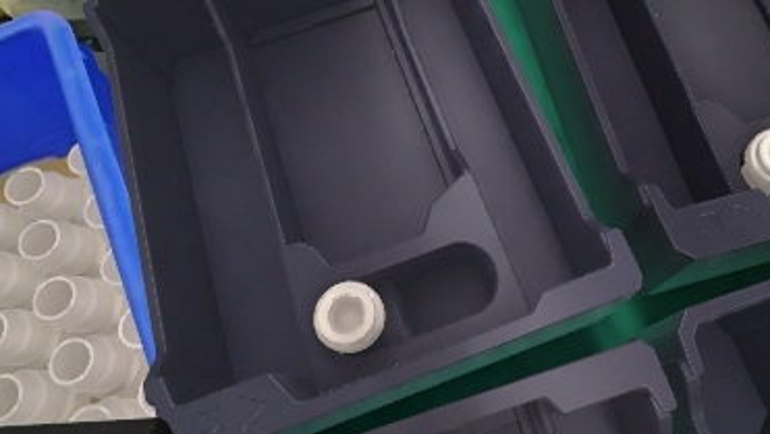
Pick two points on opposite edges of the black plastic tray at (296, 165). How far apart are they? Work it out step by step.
Real span ≈ 19.9 cm
Edges: (135, 229), (524, 75)
Span in pixels = √((524 - 135)² + (229 - 75)²) = 418 px
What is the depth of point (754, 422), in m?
0.28
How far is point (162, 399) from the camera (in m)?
0.22
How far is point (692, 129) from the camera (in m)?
0.30
